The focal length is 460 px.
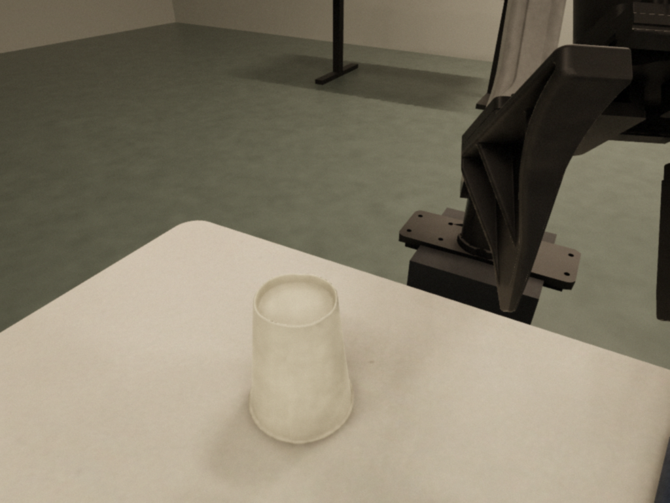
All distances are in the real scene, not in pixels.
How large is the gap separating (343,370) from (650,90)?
0.23 meters

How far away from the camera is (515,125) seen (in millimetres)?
185

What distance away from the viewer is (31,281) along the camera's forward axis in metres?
1.63

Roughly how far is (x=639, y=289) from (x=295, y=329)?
171.5 centimetres

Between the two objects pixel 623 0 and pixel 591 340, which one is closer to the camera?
pixel 623 0

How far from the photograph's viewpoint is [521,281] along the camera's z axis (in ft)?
0.66

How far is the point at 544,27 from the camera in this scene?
0.42 metres

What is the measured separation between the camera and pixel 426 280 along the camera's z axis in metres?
0.53

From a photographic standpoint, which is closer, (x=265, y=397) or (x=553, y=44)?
(x=265, y=397)

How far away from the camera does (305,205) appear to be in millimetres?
2080

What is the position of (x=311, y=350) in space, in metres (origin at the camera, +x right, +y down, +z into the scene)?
(-0.014, 0.060, 0.280)

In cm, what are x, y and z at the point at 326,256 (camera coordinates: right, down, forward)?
(-3.1, 1.9, 175.8)

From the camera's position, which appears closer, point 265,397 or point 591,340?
point 265,397

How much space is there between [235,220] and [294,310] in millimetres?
1738

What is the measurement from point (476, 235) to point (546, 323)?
1.10m

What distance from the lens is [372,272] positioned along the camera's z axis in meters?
1.68

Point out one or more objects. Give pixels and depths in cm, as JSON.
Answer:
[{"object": "white cup", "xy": [320, 386], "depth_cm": 29.7}]

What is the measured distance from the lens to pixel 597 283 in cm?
163.0
